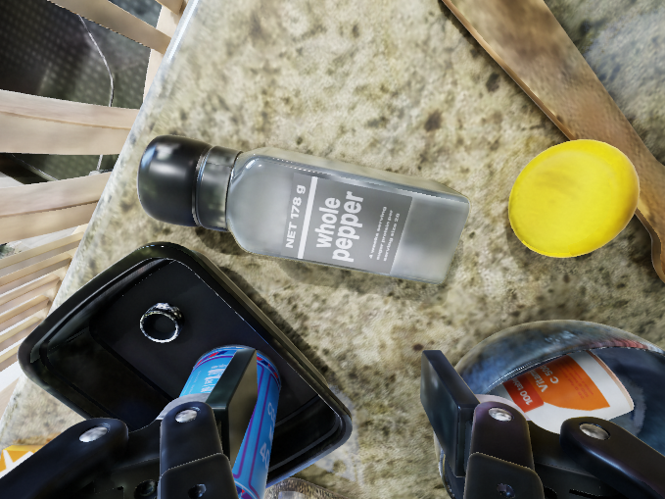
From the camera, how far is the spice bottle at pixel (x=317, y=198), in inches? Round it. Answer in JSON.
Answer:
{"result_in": 6}
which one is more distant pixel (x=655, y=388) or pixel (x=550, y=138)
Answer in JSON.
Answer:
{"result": "pixel (x=655, y=388)"}
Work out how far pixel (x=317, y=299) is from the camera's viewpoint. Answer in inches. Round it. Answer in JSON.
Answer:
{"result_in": 10}
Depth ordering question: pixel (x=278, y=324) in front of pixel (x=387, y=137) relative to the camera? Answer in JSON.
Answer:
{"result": false}
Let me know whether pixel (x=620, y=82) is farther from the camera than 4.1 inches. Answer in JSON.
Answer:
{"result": true}
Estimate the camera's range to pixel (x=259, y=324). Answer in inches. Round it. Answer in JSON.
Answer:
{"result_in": 8}
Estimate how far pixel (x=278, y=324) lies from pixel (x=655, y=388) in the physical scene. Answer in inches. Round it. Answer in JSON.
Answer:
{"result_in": 12}
